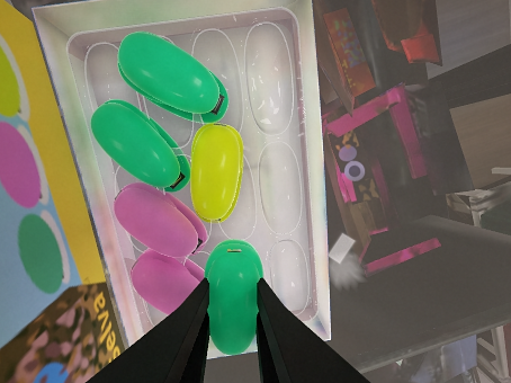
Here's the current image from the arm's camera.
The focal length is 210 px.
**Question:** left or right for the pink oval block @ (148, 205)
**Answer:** Left

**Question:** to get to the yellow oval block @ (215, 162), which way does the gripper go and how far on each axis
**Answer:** Left by 0 inches, up by 2 inches, forward by 1 inch

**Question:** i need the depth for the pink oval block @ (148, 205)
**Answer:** 4 inches

